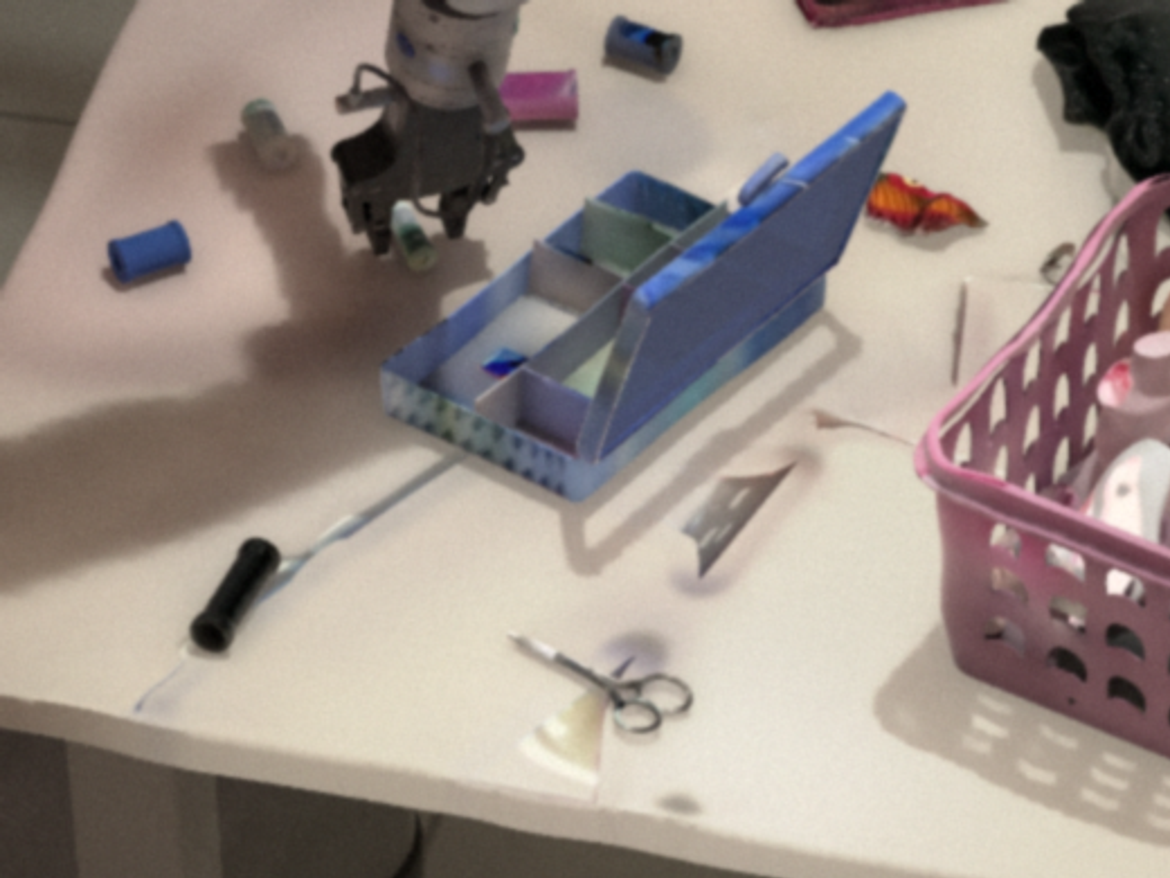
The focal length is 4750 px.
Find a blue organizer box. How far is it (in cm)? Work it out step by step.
Pixel: (563, 350)
Opposite edges: (462, 447), (899, 95)
Size in the image = sqrt((899 - 462)**2 + (447 - 95)**2) = 561 px
Actual size ~ 26.0 cm
Depth = focal length * actual size / size in the image = 4750 * 26.0 / 561 = 220.1 cm
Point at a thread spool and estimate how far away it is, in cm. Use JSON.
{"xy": [280, 149], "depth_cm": 236.6}
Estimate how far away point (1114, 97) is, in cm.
238.0
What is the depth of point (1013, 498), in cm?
200.8
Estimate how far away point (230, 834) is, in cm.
270.9
